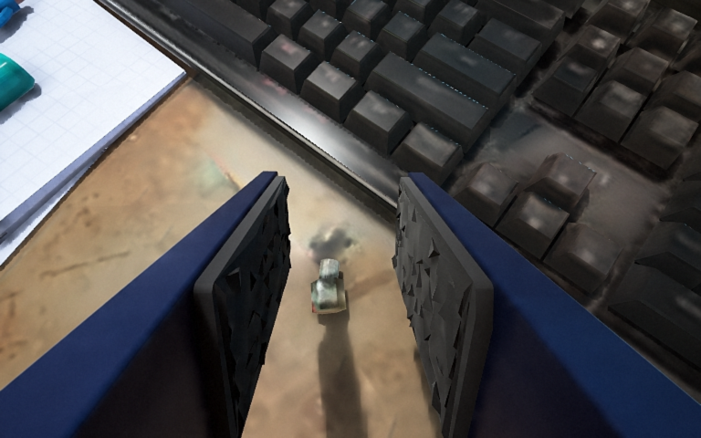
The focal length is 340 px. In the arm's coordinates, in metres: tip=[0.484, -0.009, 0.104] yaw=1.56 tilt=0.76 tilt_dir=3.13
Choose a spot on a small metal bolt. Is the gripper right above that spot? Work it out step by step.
Small metal bolt: pixel (328, 298)
Spot straight below the gripper: (342, 271)
Offset right in the image ≈ -0.005 m
Offset up in the image ≈ -0.012 m
Image right, in the arm's axes = (cos(yaw), sin(yaw)) = (cos(1.56), sin(1.56)) = (0.011, 1.000)
Image up, in the arm's axes = (-sin(yaw), cos(yaw)) = (-1.000, 0.011)
Move = offset right · image right + offset up · image up = -0.005 · (0.011, 1.000) + (-0.012) · (-1.000, 0.011) = (0.012, -0.005) m
Goal = tip + move = (0.484, -0.009) + (0.012, -0.005) = (0.496, -0.014) m
Distance to move = √(0.012² + (-0.005)²) = 0.013 m
Lined up (within 0.02 m)? 0.013 < 0.02, so yes
